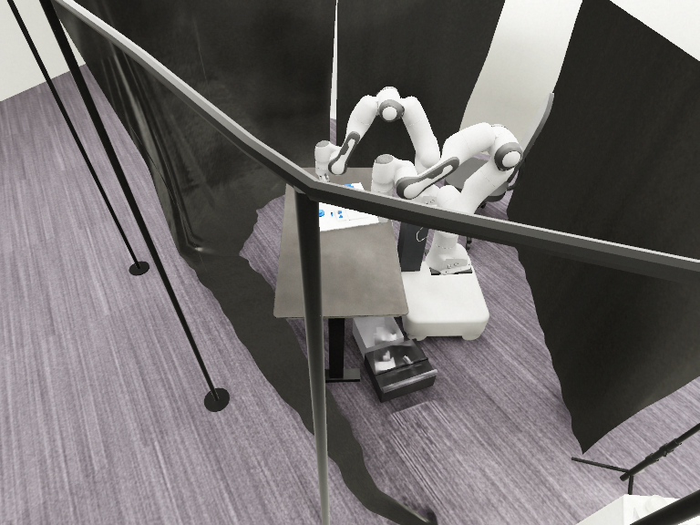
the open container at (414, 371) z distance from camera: 2.32 metres
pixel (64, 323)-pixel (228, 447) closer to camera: pixel (228, 447)
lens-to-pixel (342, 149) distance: 2.08 metres
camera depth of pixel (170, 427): 2.18 metres
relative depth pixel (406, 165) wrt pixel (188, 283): -1.27 metres
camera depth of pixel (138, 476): 2.01 metres
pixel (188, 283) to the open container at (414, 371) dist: 1.68 metres
